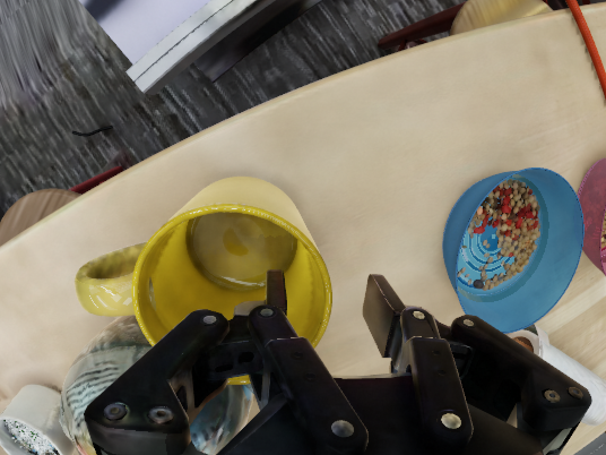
Estimate how far from the lens the blue bowl seen at 555,219 is. Report lengths in centimeters. No need to be exact.
25cm
Is point 441,215 nearer than 50cm to the camera or not?
yep
Looking at this photo, is point 140,164 or point 226,68 farther from where the picture was taken?
point 226,68
I want to know how far point 583,125 is from the camera. Report lengths in centimeters. No need to be exact.
25cm
Relative to the camera, is point 487,446 farther off than point 319,66?
nope
Next, the distance between the blue bowl seen at 555,219 and point 319,66. Report lengths in centimeters. No need to be exact.
102cm
Quick check: how far is point 441,215 from point 487,446? Report lengths in centimeters. No need to be exact.
21cm
